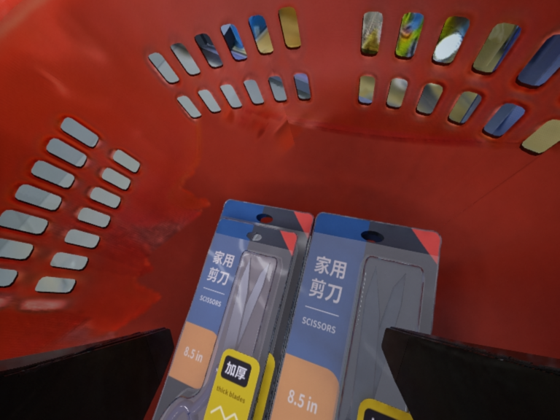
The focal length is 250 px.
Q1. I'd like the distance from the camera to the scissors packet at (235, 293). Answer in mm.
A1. The depth is 205 mm.

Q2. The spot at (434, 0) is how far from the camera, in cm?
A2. About 10.8 cm from the camera.

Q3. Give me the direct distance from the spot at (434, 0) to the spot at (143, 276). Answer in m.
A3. About 0.279 m, straight-line.

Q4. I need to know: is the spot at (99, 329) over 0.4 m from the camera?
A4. No.

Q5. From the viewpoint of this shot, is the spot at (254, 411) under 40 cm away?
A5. Yes.

